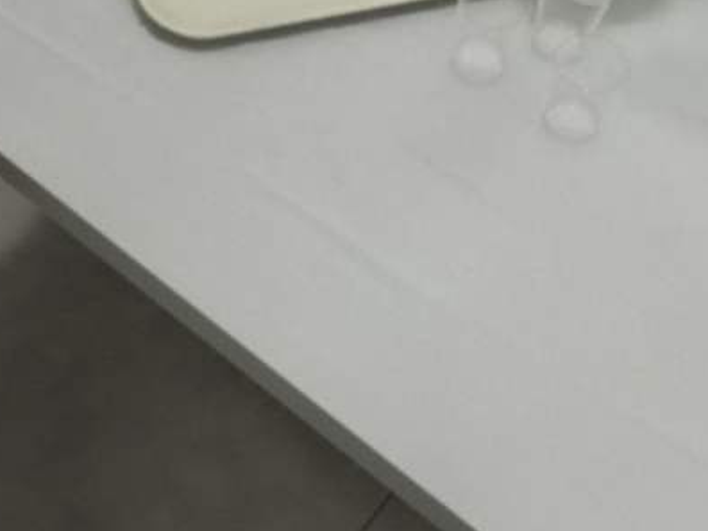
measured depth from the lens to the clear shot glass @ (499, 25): 0.75 metres
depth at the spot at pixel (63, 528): 1.40 metres
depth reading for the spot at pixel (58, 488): 1.42 metres
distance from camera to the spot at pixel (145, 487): 1.43 metres
